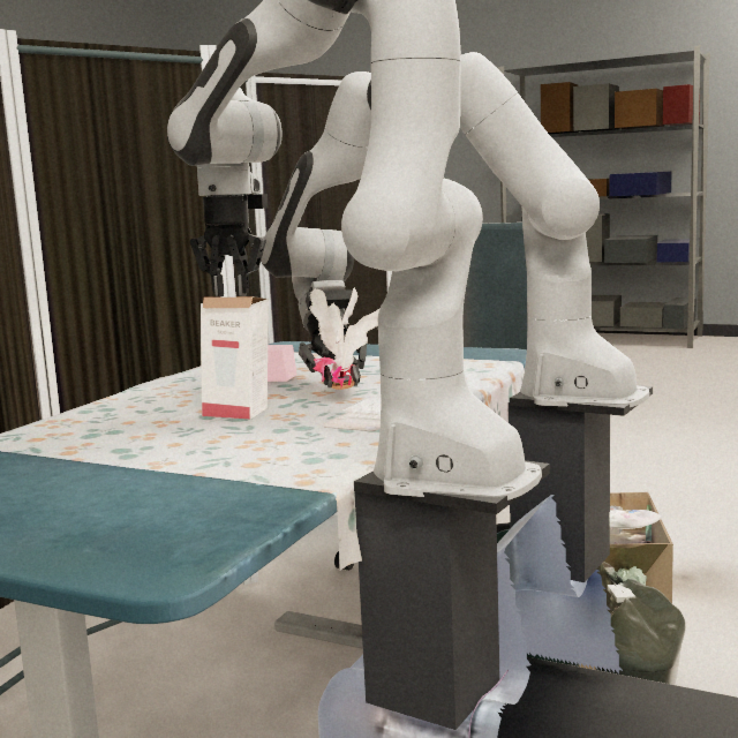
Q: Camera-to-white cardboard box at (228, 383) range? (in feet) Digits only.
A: 5.2
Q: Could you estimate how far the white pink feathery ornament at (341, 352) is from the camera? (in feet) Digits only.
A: 5.6
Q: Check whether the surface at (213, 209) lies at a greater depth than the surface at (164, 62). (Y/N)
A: N
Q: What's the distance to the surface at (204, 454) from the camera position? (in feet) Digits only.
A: 4.6
